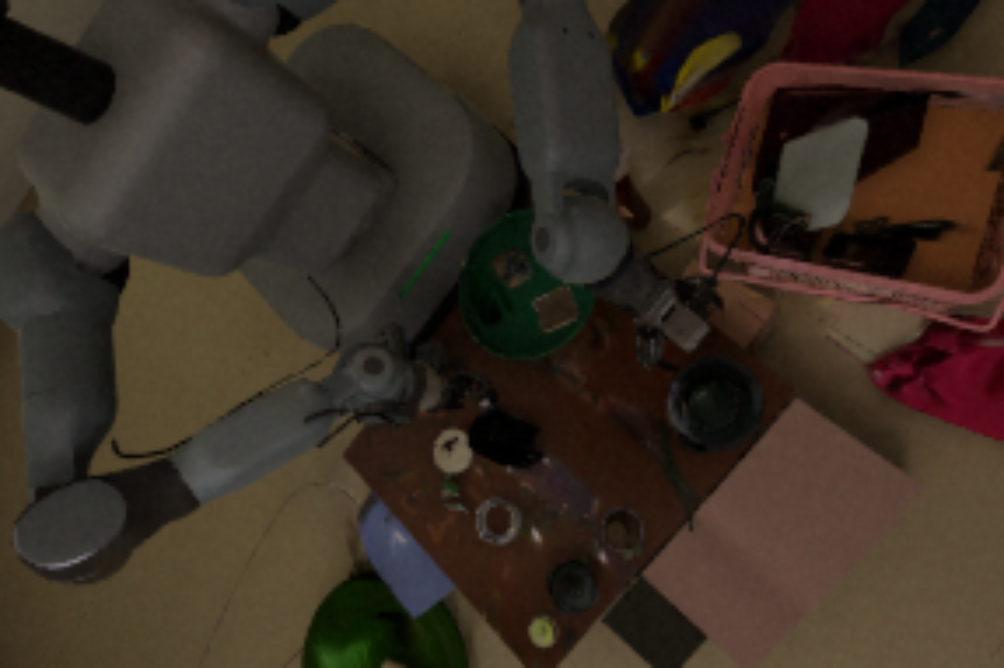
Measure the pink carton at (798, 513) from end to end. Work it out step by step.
Physical span ≈ 37.1 cm
Opposite edges: (699, 626), (860, 443)
Apparent span = √((860 - 699)² + (626 - 443)²) = 244 px
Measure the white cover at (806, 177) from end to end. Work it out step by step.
Physical span ≈ 14.2 cm
Opposite edges: (795, 223), (819, 129)
Apparent span = √((819 - 795)² + (223 - 129)²) = 97 px
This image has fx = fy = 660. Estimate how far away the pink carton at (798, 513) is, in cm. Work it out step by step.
Depth = focal length × physical span / apparent span = 660 × 37.1 / 244 = 100.4 cm
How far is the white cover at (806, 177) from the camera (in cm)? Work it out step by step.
Depth = focal length × physical span / apparent span = 660 × 14.2 / 97 = 96.6 cm
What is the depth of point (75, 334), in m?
0.757
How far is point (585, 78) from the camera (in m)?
0.677
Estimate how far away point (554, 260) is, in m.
0.682
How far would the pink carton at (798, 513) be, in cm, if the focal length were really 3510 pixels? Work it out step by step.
Depth = focal length × physical span / apparent span = 3510 × 37.1 / 244 = 533.7 cm
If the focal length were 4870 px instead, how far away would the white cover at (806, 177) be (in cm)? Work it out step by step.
Depth = focal length × physical span / apparent span = 4870 × 14.2 / 97 = 712.9 cm
